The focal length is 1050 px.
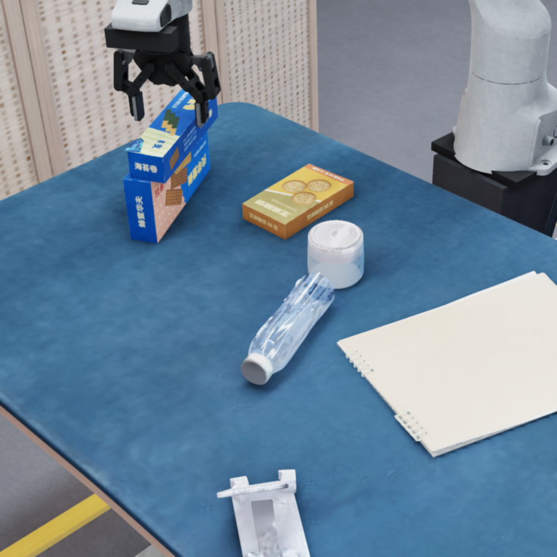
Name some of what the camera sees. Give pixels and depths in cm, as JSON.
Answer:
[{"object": "round container", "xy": [344, 235], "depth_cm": 134.5}, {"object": "clear plastic bottle", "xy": [283, 328], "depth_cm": 122.0}, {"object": "flat beige stationery", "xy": [483, 373], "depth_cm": 120.8}, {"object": "white phone stand", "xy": [278, 525], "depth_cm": 103.3}]

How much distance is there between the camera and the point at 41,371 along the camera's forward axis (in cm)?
124.7

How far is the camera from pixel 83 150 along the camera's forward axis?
2234mm

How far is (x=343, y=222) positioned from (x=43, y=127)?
97.4 cm

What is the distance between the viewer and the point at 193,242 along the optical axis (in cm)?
145.8

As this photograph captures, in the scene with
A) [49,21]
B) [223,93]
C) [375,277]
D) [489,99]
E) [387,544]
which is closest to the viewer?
[387,544]

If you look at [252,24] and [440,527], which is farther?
[252,24]

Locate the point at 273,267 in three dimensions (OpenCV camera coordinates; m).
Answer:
(-0.006, -0.015, 1.402)

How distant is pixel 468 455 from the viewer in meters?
1.111

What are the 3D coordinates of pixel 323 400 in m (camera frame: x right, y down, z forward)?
(0.051, 0.138, 1.188)

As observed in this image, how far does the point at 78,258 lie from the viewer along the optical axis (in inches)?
56.58

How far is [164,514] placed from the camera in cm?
106.0

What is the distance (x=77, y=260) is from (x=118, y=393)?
28.8cm

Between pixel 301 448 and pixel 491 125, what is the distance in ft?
2.115

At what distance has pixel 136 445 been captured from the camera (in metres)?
1.141

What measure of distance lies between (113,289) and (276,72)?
1.438 metres

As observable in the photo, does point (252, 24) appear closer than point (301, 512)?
No

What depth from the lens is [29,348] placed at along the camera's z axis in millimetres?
1281
